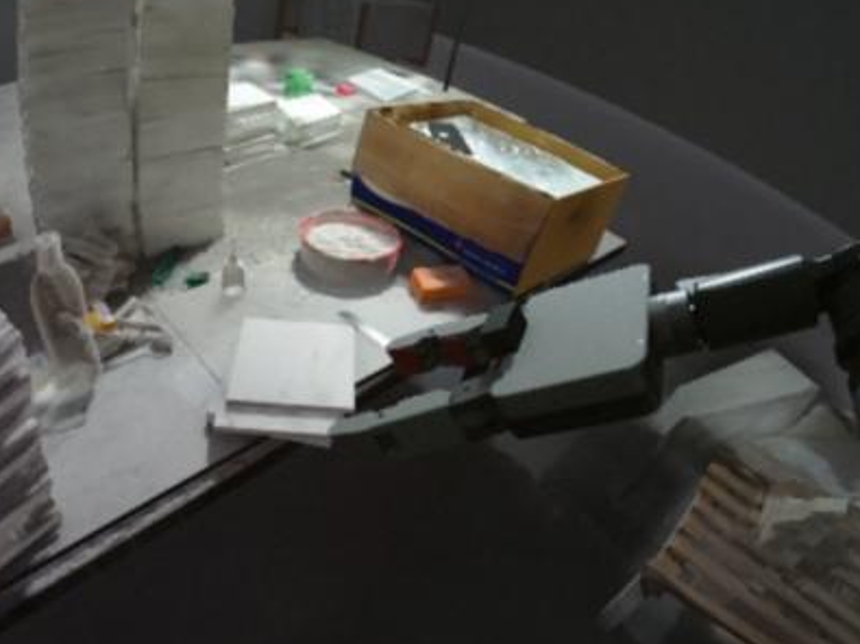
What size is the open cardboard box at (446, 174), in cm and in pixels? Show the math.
Real size ≈ 50.7 cm
Opposite edges: (361, 131), (596, 249)
Size in pixels = √((596 - 361)² + (249 - 131)²) = 263 px
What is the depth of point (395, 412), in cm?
44.6
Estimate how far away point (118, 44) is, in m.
0.609
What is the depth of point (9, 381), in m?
0.370
